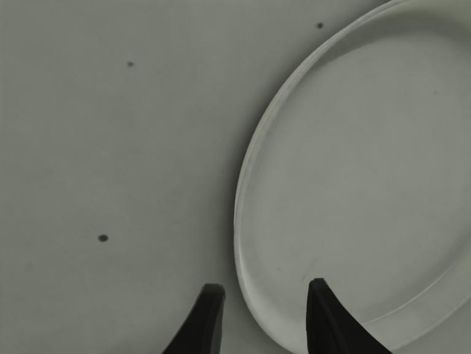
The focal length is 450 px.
- Is the gripper more to the left than pixel 457,109 is?
- yes
- Nearer to the end effector: pixel 374,77 or pixel 225,337?
- From the fingertips, the nearer of pixel 225,337 and pixel 374,77 is pixel 225,337.
- How much up or down, in tool terms, separates the jaws' aim from pixel 457,109? Round it.
- In the wrist camera image, the vertical offset of pixel 457,109 from the gripper's pointing line is 4 centimeters up.
- What's the z-distance of pixel 457,109 from the camera? Round it.
- The estimated depth of pixel 457,109 from the camera is 23 centimeters.
